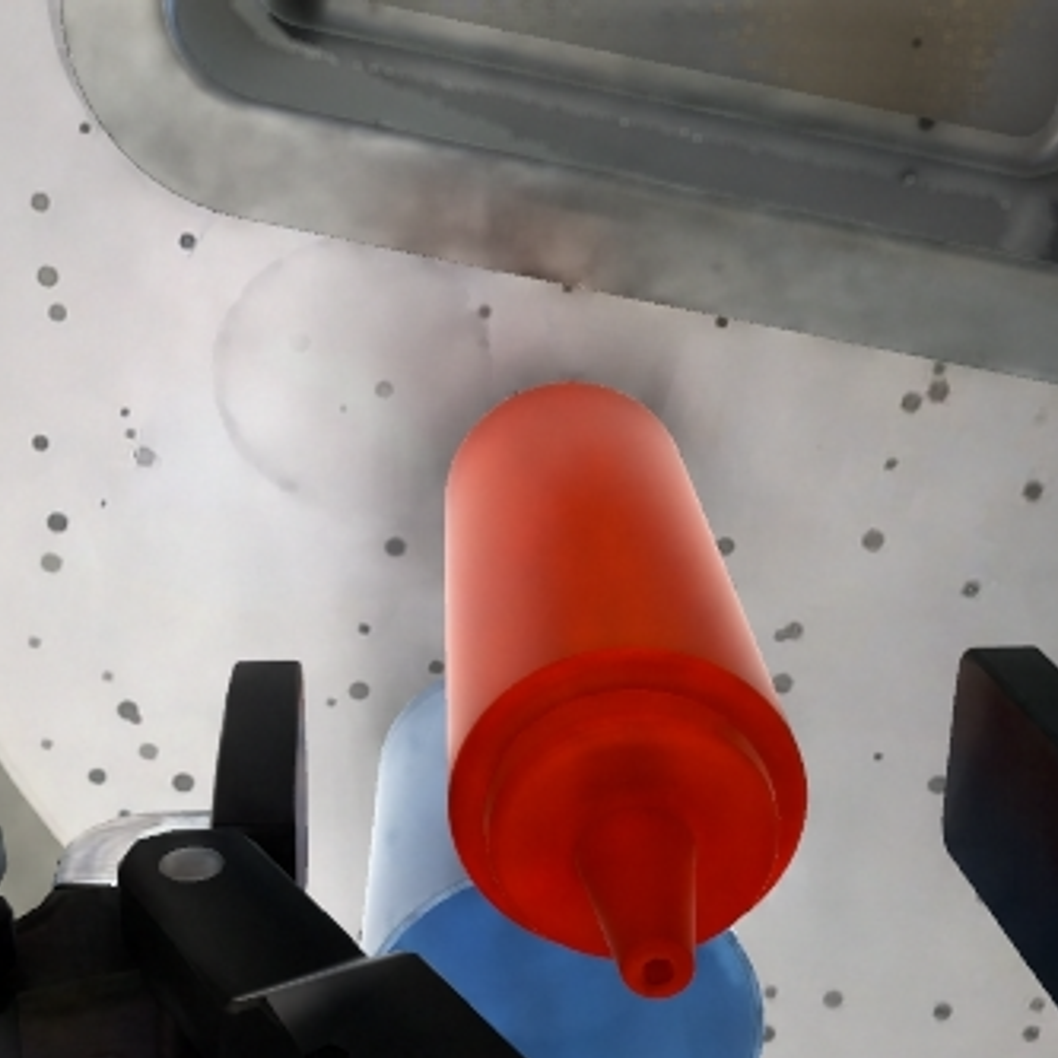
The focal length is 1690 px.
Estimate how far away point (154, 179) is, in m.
0.228
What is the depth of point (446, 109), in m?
0.242
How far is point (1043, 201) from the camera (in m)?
0.270
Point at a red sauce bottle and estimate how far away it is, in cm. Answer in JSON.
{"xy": [602, 776], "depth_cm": 15.6}
